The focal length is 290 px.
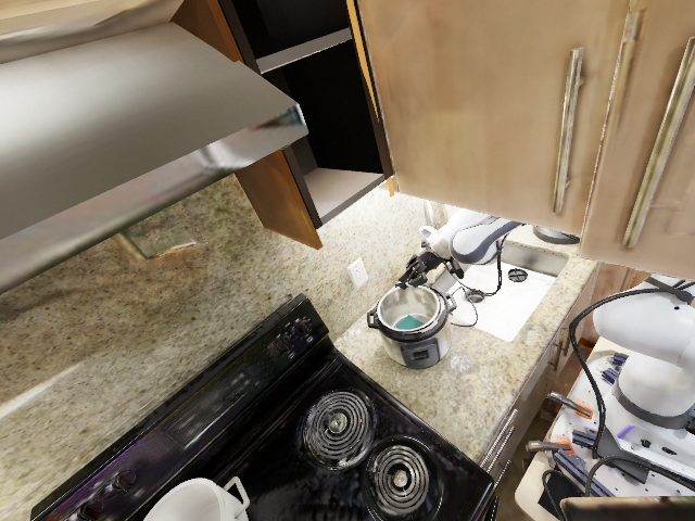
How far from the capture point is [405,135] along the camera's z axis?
0.61 metres

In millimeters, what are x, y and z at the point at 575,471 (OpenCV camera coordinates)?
(536, 498, 681)

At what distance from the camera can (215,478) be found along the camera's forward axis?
32.68 inches

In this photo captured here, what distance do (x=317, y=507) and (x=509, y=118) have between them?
92.6 centimetres

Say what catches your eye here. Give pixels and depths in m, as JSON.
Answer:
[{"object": "burner knob", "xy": [85, 513], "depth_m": 0.624}, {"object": "white pot", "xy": [235, 507], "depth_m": 0.689}]

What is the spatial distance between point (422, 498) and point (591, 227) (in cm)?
66.7

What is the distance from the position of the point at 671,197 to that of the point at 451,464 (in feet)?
2.29

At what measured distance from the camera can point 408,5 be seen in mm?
455

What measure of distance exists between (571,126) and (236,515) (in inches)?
38.25

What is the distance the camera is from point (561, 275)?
43.49 inches

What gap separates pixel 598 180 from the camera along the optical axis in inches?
13.65

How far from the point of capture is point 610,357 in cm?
87.5

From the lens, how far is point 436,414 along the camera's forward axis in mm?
855

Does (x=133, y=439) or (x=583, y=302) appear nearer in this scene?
(x=133, y=439)

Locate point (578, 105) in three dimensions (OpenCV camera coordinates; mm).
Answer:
(287, -193, 360)

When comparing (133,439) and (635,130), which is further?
(133,439)

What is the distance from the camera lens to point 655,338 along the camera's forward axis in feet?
1.70

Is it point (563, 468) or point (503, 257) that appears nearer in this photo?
point (563, 468)
